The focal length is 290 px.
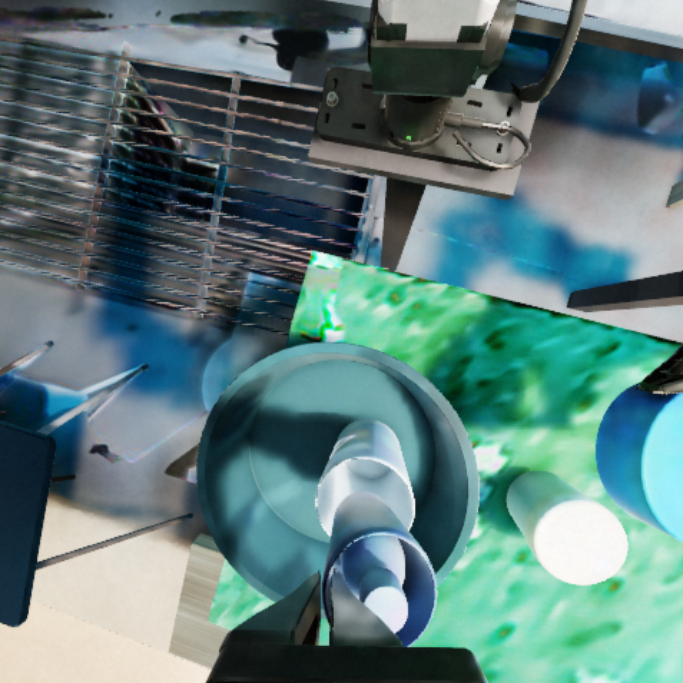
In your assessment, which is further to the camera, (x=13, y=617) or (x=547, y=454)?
(x=13, y=617)

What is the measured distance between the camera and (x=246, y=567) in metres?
0.280

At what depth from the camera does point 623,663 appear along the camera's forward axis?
309 mm

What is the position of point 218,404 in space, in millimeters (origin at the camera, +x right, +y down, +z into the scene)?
(-117, 60, 274)

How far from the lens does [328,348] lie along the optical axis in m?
0.259

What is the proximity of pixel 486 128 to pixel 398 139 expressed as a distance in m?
0.083

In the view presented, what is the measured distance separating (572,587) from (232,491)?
384 millimetres

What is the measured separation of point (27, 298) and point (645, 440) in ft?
5.390

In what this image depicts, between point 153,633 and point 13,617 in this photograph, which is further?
point 153,633

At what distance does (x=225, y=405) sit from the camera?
27.4 centimetres

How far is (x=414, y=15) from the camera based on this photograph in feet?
0.506

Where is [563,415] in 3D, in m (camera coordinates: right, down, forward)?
(0.236, 0.080, 0.305)

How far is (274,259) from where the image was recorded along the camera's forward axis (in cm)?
95.6

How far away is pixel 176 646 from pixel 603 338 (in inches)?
35.36

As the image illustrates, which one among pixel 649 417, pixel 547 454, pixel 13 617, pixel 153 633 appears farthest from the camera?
pixel 153 633

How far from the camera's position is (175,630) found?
0.569 meters

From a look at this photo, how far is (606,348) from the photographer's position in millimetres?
298
